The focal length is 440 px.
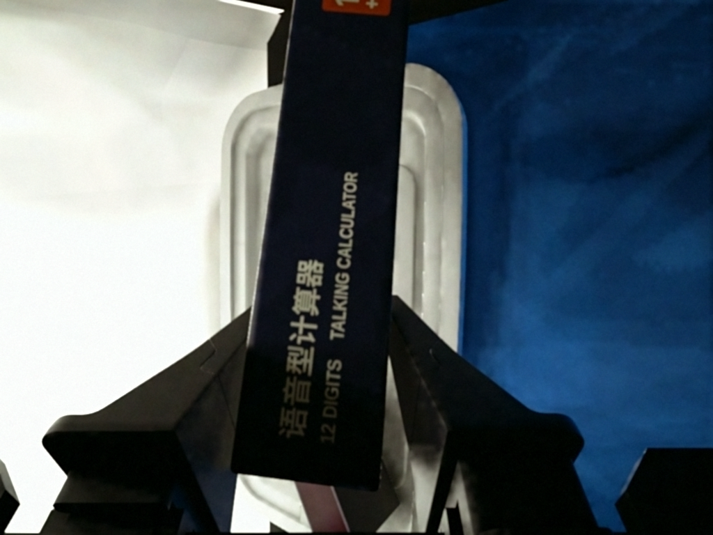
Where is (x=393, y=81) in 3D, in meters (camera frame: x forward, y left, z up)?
(0.139, -0.012, 0.059)

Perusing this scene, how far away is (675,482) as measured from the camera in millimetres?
78

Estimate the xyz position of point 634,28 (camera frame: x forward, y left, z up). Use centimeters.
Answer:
(24.2, -15.3, 13.2)

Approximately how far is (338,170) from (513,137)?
7.49 inches

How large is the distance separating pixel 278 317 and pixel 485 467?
0.210 feet

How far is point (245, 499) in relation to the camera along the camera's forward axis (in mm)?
424

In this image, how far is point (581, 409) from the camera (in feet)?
0.90

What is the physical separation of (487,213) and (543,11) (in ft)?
0.41

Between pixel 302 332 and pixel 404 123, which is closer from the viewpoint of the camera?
pixel 302 332

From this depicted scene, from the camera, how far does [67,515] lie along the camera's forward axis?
94 mm

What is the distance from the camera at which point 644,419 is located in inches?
10.03

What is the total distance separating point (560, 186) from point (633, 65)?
0.07m

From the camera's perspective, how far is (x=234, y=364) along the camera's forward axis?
0.383ft

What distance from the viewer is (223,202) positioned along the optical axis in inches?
16.00

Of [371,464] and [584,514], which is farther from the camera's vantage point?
[371,464]

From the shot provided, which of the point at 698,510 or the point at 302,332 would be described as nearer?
the point at 698,510

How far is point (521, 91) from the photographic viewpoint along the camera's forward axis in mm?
276
